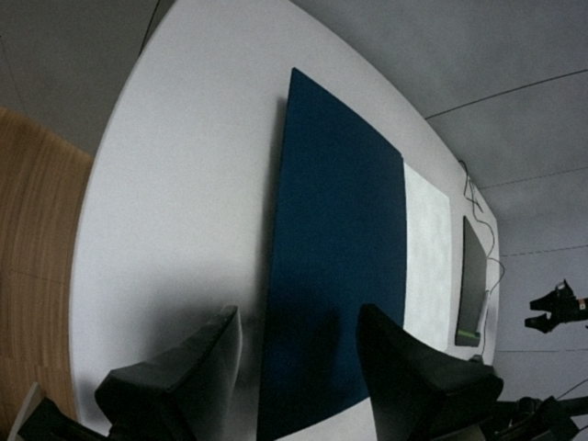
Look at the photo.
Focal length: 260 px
Out of the spot at (239,400) and the notebook at (401,261), closest to the camera is the spot at (239,400).
Looking through the camera, the spot at (432,343) is about two hundred forty-two millimetres away.
Of the spot at (378,392) and the spot at (124,64), the more remote from the camera is the spot at (124,64).
The camera sees the spot at (409,48) at a depth of two hundred forty-two millimetres.
The depth at the spot at (218,340) is eighty millimetres.
In the real scene, the notebook at (401,261) and the spot at (124,64) are separated by four hundred thirty-eight millimetres, point to point.
The z-distance from the camera to the spot at (51,341) is four hundred seventy-six millimetres.
